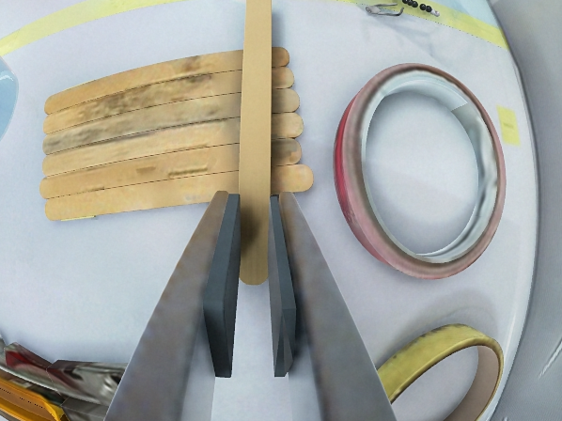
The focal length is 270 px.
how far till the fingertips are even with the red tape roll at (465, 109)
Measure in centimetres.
2.6 centimetres from the fingertips.
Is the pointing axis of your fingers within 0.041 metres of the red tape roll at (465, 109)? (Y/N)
N
